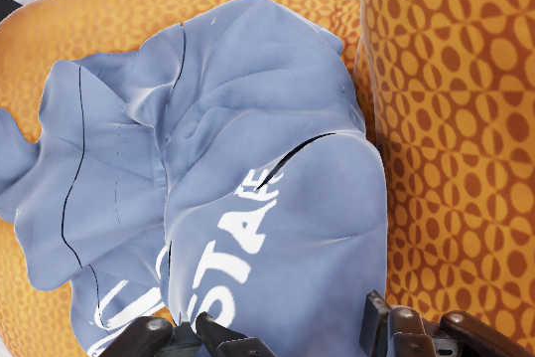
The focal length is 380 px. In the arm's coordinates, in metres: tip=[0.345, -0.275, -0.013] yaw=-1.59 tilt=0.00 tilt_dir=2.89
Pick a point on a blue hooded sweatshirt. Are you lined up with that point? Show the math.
Blue hooded sweatshirt: pixel (253, 171)
Where the gripper would land: (280, 267)
Gap right in the image: about -0.014 m
Gap up in the image: about 0.047 m
Image right, in the arm's axes = (cos(yaw), sin(yaw)) = (cos(-1.59), sin(-1.59)) = (-0.019, -1.000)
Image up, in the arm's axes = (-sin(yaw), cos(yaw)) = (1.000, -0.019)
Move = gap right * image right + gap up * image up = -0.014 * (-0.019, -1.000) + 0.047 * (1.000, -0.019) = (0.047, 0.013) m
Goal = tip + move = (0.345, -0.275) + (0.047, 0.013) = (0.392, -0.262) m
Distance to move = sqrt(0.047^2 + 0.013^2) = 0.049 m
Lined up (within 0.02 m)? 0.049 >= 0.02, so no
